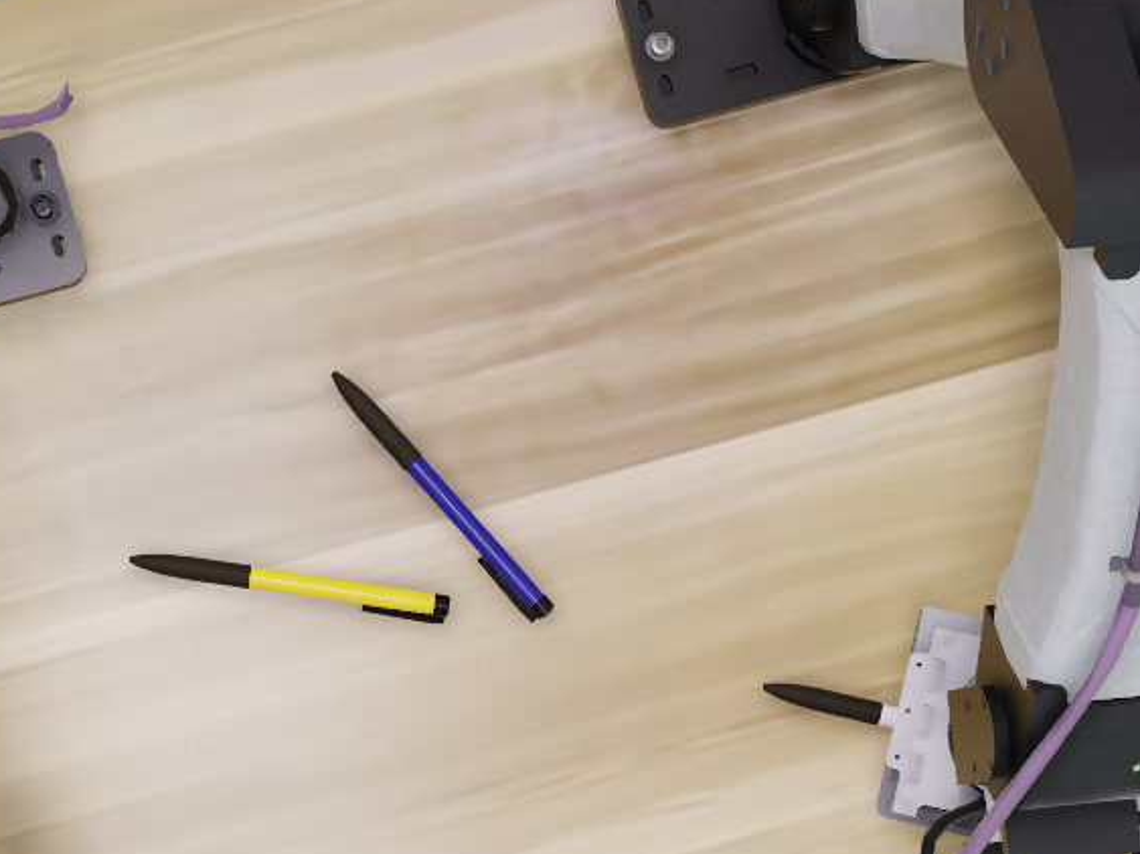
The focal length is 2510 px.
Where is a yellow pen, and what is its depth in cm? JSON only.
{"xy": [403, 600], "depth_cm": 113.5}
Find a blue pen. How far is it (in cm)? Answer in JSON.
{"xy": [515, 589], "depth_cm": 114.1}
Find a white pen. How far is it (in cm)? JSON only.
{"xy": [889, 715], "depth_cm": 114.9}
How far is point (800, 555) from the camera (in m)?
1.157
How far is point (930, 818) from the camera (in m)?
1.072
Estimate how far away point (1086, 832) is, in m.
0.924
